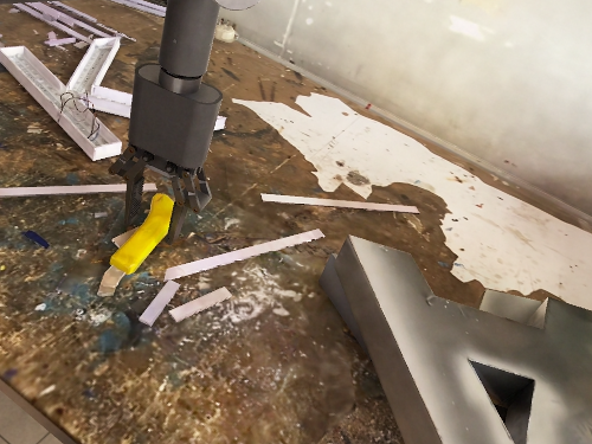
The yellow utility knife at 163,205 is how far from the short strip at 186,313? No need to be exact.
Looks like 16 cm.
Please report the distance between the lens and the spot at pixel 297,205. No need to be exact.
It's 84 cm away.
Which is at a greater distance from the camera, the short strip at 186,313 or the yellow utility knife at 163,205?
The yellow utility knife lies farther out.
What's the camera depth reading for the white strip at 179,272? No need to be exact.
I'd estimate 66 cm.
Quick sanity check: the spot at pixel 589,380 more than 80 cm out from the camera? (yes/no)
no
Along the viewing direction, how far away is the spot at pixel 345,435? No need to be exact.
That's 57 cm.
how far is the spot at pixel 589,380 from the white strip at 179,272 in real life
No need to be exact.
~45 cm
How far from the spot at pixel 174,334 is the spot at pixel 211,413? No need to be exact.
About 10 cm.
